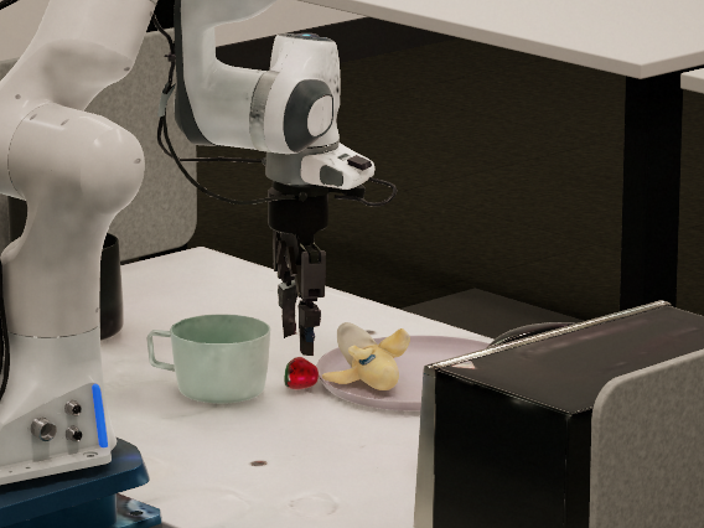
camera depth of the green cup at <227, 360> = 4.40 meters
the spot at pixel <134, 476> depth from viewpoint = 3.93 meters
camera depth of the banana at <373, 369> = 4.44 meters
